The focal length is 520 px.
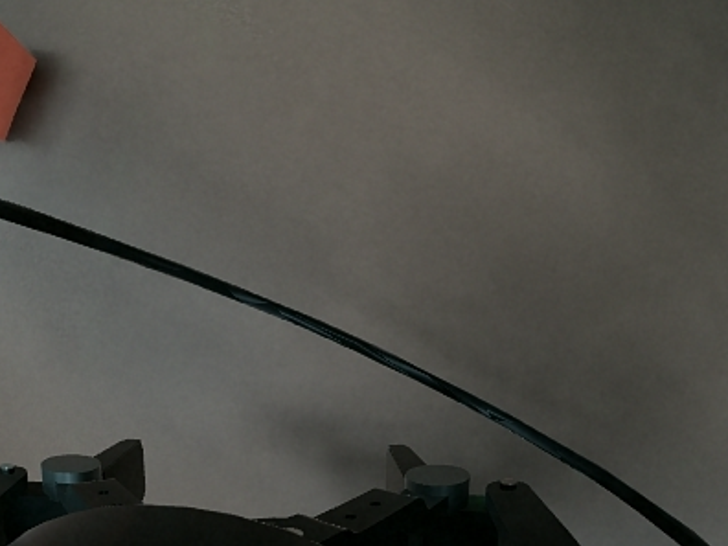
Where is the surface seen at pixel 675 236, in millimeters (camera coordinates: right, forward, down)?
(213, 312, -23)

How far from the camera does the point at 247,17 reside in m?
0.295

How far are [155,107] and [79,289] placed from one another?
118mm

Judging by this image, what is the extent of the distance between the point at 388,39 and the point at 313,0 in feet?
0.180

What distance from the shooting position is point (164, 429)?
27.2cm

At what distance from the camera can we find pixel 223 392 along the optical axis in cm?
27.7

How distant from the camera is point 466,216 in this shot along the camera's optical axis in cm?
29.8

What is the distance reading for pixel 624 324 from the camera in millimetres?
303

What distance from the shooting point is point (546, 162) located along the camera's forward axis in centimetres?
30.6

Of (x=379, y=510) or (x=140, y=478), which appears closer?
(x=379, y=510)

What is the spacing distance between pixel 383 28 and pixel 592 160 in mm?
157

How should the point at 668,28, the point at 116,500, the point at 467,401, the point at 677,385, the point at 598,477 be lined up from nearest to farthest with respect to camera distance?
the point at 116,500
the point at 598,477
the point at 467,401
the point at 677,385
the point at 668,28

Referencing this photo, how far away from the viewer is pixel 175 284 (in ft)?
0.914

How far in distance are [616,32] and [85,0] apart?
37.6cm

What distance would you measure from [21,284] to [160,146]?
122mm

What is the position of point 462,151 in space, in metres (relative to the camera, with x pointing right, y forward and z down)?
(0.059, 0.301, -0.071)

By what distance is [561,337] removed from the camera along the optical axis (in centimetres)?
29.8

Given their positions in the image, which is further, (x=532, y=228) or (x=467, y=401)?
(x=532, y=228)

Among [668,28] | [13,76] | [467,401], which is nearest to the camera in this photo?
[467,401]

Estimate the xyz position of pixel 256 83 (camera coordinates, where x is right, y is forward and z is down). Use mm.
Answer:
(-63, 292, -113)

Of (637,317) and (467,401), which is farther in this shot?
(637,317)

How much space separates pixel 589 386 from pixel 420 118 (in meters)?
0.193

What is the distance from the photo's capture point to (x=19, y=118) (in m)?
0.275
